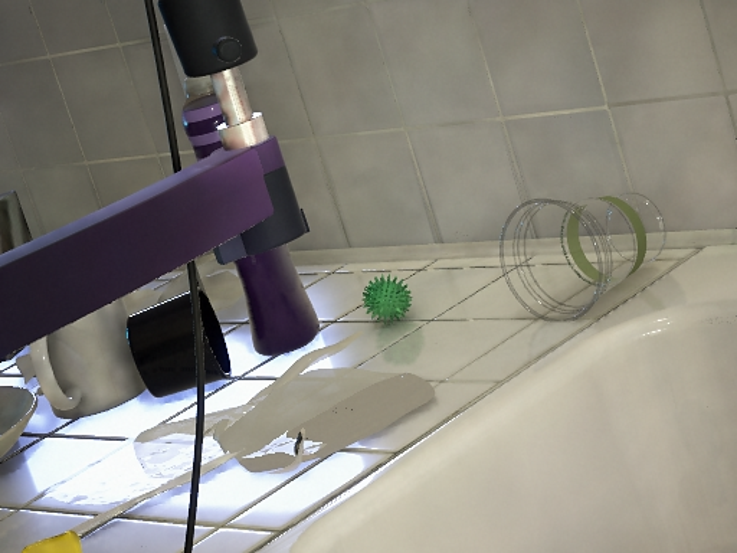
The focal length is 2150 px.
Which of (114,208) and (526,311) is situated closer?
(114,208)

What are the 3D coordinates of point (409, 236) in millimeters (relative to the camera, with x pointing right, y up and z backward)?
(36, 34, -1863)

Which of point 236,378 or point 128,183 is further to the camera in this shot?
point 128,183

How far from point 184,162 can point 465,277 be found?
38.8cm

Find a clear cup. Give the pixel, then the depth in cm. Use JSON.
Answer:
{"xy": [559, 282], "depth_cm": 161.0}

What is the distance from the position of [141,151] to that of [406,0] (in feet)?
1.363

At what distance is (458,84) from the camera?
175.2cm

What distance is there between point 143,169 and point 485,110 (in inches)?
18.11

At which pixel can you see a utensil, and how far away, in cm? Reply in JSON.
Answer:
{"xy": [169, 484], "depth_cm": 146.1}

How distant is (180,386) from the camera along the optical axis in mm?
1668

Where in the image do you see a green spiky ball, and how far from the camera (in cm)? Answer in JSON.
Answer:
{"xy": [383, 306], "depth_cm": 167.9}

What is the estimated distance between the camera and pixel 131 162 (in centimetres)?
208.6

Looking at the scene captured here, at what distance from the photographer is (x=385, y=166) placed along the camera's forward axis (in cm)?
184.9

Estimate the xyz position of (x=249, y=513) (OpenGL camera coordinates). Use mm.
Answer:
(-76, -152, -1381)

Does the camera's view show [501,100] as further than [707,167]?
Yes

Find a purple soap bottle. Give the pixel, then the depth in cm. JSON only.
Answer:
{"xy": [275, 277], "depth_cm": 167.2}

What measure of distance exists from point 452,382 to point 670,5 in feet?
1.067

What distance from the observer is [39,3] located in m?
2.086

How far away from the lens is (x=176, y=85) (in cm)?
199.5

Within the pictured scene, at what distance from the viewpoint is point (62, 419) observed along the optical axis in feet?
5.634

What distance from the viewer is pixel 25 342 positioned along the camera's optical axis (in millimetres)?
643
